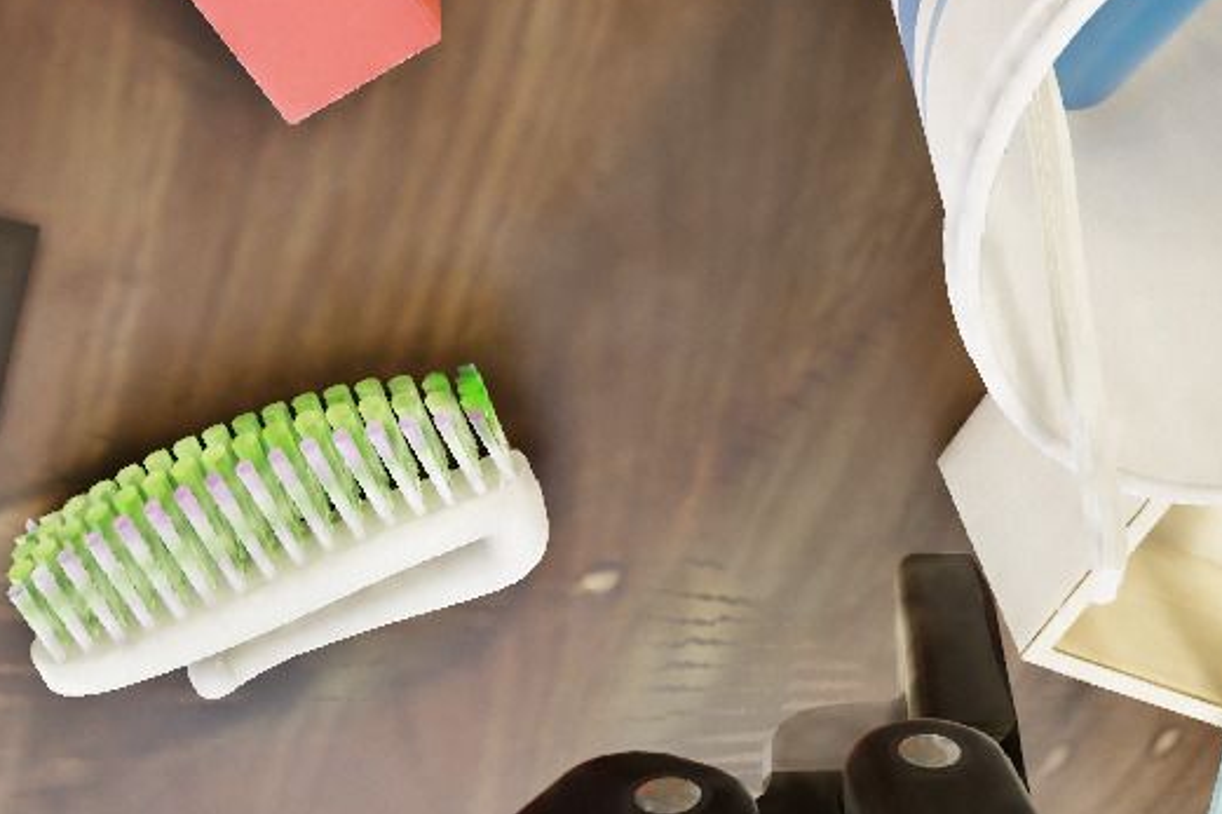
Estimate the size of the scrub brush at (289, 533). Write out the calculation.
Physical size ≈ 10.0 cm
Edges: (35, 631), (508, 449)
Apparent size = √((508 - 35)² + (631 - 449)²) = 507 px
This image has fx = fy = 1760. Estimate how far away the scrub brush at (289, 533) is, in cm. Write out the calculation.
Distance from the camera = focal length × physical size / apparent size = 1760 × 10.0 / 507 = 34.7 cm
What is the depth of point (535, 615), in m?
0.380
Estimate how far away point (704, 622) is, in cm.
38.9
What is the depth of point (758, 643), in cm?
39.5
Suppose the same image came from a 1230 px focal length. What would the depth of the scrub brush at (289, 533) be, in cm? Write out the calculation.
Distance from the camera = focal length × physical size / apparent size = 1230 × 10.0 / 507 = 24.3 cm
